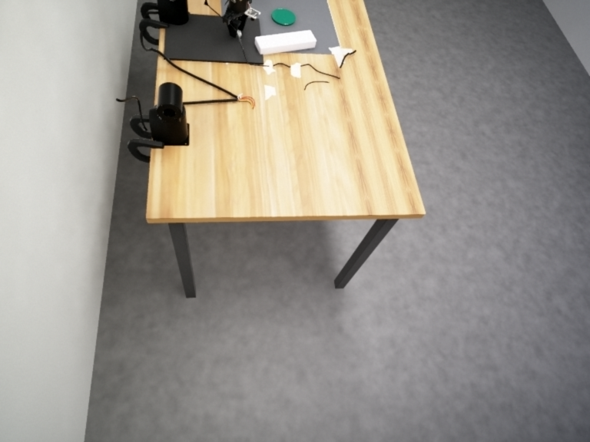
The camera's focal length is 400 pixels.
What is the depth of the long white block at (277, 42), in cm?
135.3
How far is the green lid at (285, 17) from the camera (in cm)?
146.7
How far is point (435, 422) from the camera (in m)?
1.562
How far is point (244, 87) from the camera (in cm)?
123.9
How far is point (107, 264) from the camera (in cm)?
165.3
